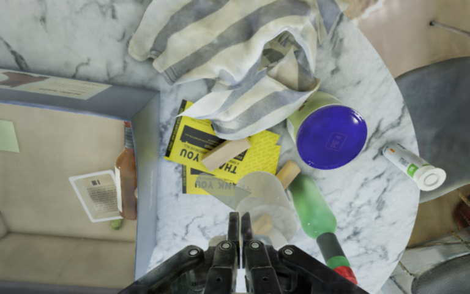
**After going 43 cm forward, am I still short of the wooden block at <229, 152>? Reply YES or NO.**
NO

**The striped cloth at <204, 34>: how do the jaws need to move on all three axes to get there in centimeters?**
left by 3.6, up by 15.2, forward by 10.8

**Would the green bottle at <302, 189> remain out ahead of the end effector after it moves 8 cm forward? Reply YES or NO.**
YES

**Gripper needs to face the white cylindrical container at <409, 159>. What's the shift across and up/down in centimeters?**
right by 23.9, up by 0.1

**Determine the lateral and vertical displacement of the end effector required to align it with the wooden block at <229, 152> in the gripper's own frame. In centimeters, please.**
left by 1.2, up by 0.3

**how far is the white cylindrical container at <409, 159> in front of gripper along the direction its pointing
In centimeters, please.**
15.5

